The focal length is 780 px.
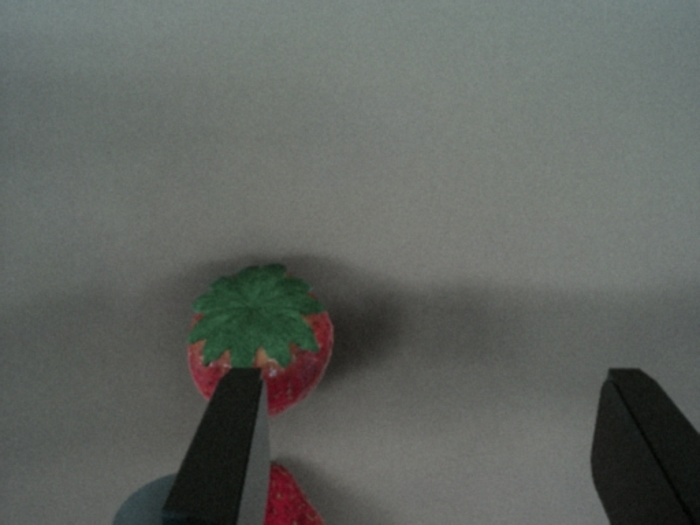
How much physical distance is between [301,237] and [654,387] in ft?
0.28

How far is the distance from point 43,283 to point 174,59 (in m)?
0.06

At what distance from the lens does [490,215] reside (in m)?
0.18

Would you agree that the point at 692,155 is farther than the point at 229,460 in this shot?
Yes

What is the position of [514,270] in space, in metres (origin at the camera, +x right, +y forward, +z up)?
(0.039, 0.185, -0.002)

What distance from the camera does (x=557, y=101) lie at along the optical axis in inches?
6.63

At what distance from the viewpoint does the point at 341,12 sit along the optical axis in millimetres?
160

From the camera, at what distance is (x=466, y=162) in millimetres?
174

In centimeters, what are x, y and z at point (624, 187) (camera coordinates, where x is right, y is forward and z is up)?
(6.2, 17.7, 1.7)

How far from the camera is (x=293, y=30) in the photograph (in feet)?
0.53

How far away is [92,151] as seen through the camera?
171mm

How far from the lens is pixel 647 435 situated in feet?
0.38

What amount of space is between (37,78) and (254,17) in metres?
0.05

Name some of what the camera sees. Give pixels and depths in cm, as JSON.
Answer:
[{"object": "strawberry", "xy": [270, 332], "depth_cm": 15.7}]

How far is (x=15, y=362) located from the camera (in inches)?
7.60

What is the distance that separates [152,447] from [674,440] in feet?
0.45

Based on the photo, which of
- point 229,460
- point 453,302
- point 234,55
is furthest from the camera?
point 453,302

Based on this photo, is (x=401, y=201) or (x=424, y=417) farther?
(x=424, y=417)
